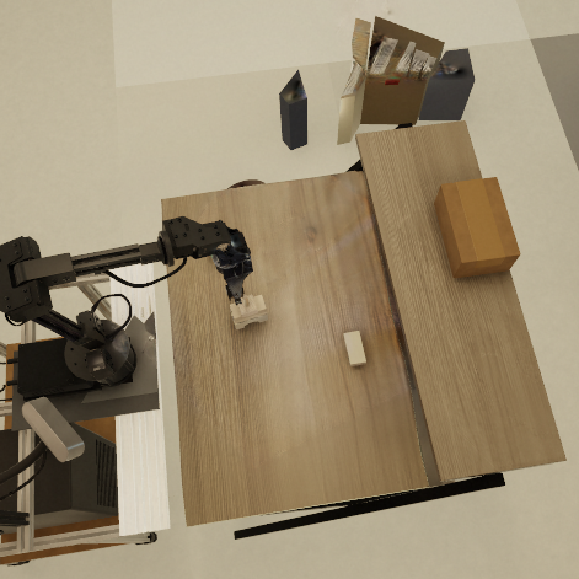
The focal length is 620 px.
<question>For the log: distance between the cardboard box at x=464, y=223 and the spot at pixel x=416, y=166? Answer in inches. Leave out the unit.</question>
<answer>6.9</answer>
<question>Is the spot at pixel x=416, y=166 or is the spot at pixel x=461, y=424 the farther one from the camera?</question>
<answer>spot at pixel x=416, y=166</answer>
<question>What depth would a depth sensor at the camera report for the spot at pixel x=378, y=305? Answer in inches. Leave out the unit.</question>
<answer>45.4</answer>
<question>Depth of the cardboard box at x=464, y=223 from the viewer? Answer in inches. Leave out the unit.</question>
<answer>39.2</answer>
<question>In this photo, does the spot at pixel x=35, y=365 lie less than 22 inches from the point the shot was taken from? (Y/N)</question>
<answer>N</answer>
